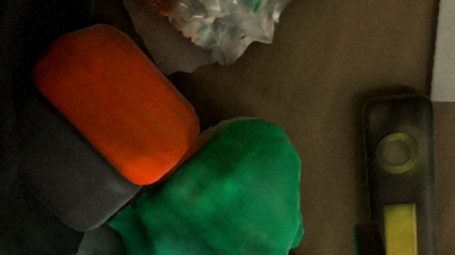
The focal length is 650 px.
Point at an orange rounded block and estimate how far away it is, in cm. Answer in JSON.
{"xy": [110, 149], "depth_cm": 19.0}
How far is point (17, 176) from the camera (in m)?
0.20
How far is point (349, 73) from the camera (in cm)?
23.5
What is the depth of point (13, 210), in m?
0.20
